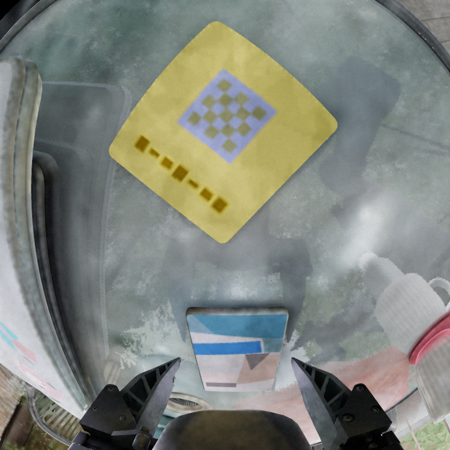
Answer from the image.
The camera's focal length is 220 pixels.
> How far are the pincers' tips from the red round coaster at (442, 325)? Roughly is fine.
22 centimeters
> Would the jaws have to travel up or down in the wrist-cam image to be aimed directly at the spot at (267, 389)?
Down
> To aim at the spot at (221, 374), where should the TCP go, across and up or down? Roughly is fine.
Left: 1 centimeter, down: 2 centimeters
